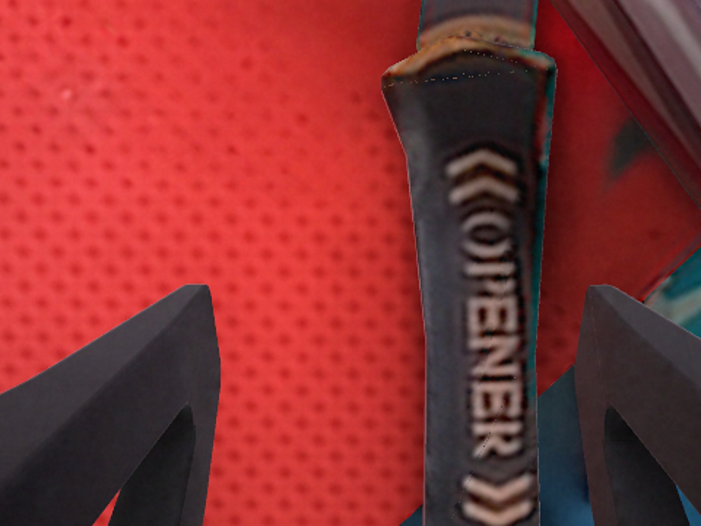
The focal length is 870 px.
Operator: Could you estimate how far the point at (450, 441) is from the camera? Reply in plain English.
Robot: 0.134 m, roughly.
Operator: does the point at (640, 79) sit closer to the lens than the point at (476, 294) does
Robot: Yes.
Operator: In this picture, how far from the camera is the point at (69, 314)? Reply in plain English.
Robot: Around 0.145 m.
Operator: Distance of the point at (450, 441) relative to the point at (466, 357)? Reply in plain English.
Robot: 0.014 m
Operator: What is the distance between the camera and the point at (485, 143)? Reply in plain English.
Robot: 0.129 m or so.
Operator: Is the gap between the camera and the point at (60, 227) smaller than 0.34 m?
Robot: Yes.
